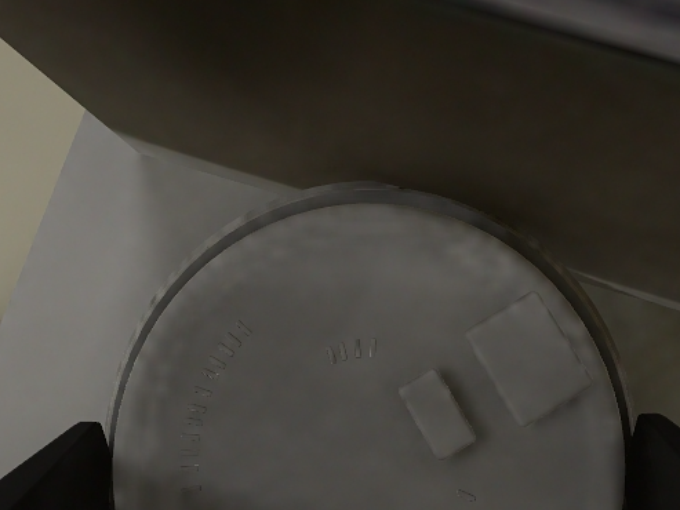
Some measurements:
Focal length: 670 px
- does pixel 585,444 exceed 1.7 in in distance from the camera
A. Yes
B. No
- A.
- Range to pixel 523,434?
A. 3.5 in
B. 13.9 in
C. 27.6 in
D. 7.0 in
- A.
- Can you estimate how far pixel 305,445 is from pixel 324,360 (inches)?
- 0.5 in
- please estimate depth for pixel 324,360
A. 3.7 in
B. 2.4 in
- A.
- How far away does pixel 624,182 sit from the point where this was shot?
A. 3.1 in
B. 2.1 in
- A.
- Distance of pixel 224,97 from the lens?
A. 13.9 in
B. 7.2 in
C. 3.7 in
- C.
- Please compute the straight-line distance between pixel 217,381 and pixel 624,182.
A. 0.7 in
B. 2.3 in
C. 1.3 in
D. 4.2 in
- B.
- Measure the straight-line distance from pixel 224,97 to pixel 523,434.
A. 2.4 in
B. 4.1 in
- A.
